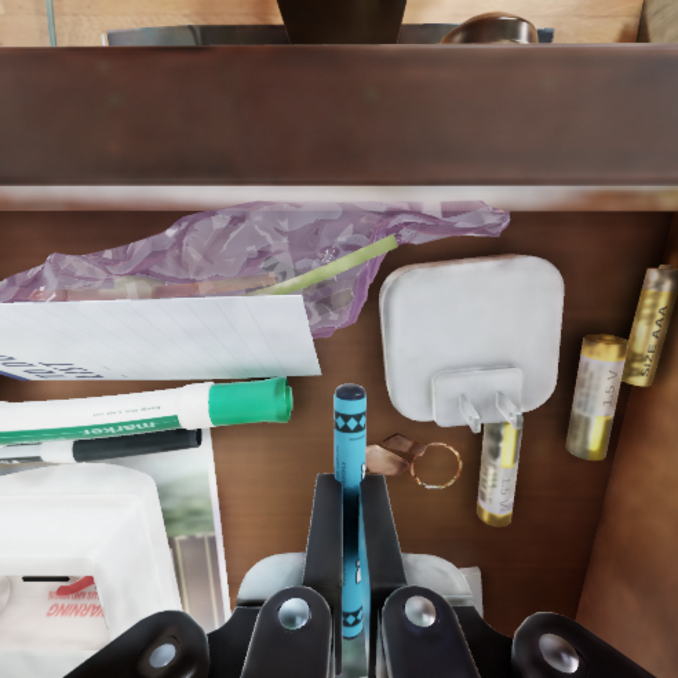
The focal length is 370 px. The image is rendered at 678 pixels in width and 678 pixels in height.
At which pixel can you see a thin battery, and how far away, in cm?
(645, 332), 13.6 cm

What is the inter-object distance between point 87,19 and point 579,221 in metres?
0.792

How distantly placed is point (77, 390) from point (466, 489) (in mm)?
175

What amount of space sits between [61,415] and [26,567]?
0.158 feet

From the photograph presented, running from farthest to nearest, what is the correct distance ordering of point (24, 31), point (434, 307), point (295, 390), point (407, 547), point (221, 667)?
point (24, 31) > point (407, 547) > point (295, 390) > point (434, 307) > point (221, 667)

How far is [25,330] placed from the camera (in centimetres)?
10.2

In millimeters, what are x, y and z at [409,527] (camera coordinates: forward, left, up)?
(173, -33, -88)

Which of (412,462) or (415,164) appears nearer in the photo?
(415,164)

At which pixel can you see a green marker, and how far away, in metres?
[152, 409], 0.135 metres

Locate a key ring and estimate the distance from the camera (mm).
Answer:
(411, 448), 158 mm

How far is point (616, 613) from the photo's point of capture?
0.523 ft

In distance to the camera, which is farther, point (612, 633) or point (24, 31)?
point (24, 31)

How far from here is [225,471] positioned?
16.5cm

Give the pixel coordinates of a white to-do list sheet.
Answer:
(284,334)

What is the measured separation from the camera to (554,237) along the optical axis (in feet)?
0.445

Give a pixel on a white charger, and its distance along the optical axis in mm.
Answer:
[498, 323], 125 mm

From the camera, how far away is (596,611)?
0.565ft

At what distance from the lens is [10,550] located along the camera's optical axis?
120mm

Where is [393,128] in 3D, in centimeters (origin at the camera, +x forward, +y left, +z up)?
(5.9, -0.9, 3.4)

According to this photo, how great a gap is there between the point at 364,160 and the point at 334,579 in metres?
0.073

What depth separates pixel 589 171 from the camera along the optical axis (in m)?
0.060

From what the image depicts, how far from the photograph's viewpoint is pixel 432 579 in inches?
2.73
